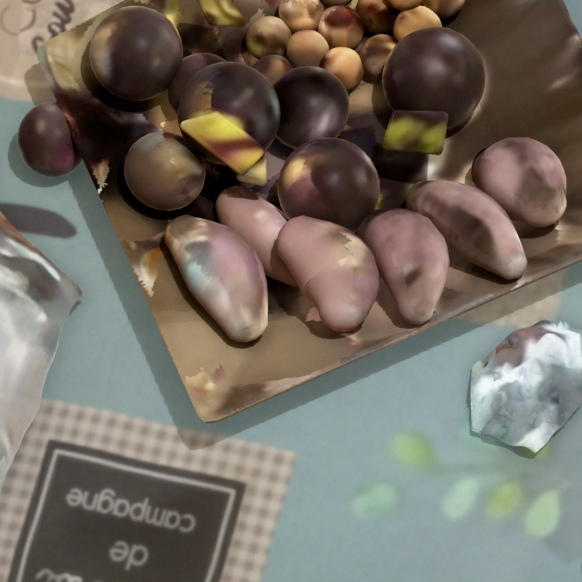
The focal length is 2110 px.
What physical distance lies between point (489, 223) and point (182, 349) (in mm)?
187

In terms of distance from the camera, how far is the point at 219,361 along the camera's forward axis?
46.98 inches

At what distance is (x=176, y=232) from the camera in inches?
47.29

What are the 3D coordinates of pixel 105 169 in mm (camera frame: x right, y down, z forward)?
(-109, -72, 1243)

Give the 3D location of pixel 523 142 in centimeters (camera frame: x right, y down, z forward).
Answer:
(13.0, -8.3, 118.1)

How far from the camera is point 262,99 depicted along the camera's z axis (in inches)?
47.36

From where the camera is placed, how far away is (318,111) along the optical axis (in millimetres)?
1218

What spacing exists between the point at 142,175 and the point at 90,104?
3.31 inches

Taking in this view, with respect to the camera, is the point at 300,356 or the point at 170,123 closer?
the point at 300,356

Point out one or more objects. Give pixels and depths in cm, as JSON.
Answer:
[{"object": "pinkish sweet potato", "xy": [532, 181], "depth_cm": 116.5}, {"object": "dark purple round fruit", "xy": [54, 140], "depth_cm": 125.1}, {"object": "crumpled silver wrapper", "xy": [532, 366], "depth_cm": 115.8}]

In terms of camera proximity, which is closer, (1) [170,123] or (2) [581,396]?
(2) [581,396]

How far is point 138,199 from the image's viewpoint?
1.221m

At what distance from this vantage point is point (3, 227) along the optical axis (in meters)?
1.249

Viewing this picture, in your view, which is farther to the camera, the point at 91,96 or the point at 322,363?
the point at 91,96

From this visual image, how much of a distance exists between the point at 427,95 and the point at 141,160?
6.57 inches

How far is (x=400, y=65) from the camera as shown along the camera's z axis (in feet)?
3.970

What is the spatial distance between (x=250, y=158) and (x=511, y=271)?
163 mm

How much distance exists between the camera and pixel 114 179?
1.240 meters
